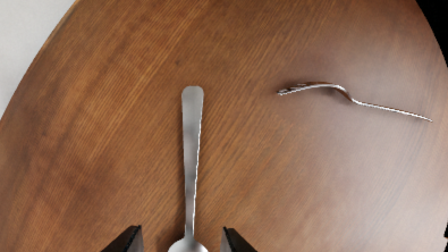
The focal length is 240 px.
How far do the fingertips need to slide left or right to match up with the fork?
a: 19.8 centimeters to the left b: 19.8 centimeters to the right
b: 19.8 centimeters to the right
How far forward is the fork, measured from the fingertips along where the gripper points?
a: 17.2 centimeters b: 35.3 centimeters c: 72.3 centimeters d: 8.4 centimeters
d: 8.4 centimeters
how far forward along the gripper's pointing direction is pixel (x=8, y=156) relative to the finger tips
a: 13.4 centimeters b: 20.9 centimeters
a: 13.4 centimeters
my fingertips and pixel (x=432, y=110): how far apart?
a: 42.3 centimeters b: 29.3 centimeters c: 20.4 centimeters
b: 29.3 centimeters
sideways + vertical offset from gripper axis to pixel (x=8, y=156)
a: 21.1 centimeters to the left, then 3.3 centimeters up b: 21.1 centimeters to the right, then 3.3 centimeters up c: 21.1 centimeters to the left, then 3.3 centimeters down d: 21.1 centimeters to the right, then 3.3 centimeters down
c: 21.1 centimeters to the left, then 3.3 centimeters down
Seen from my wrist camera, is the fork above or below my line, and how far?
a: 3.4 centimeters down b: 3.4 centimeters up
b: 3.4 centimeters up
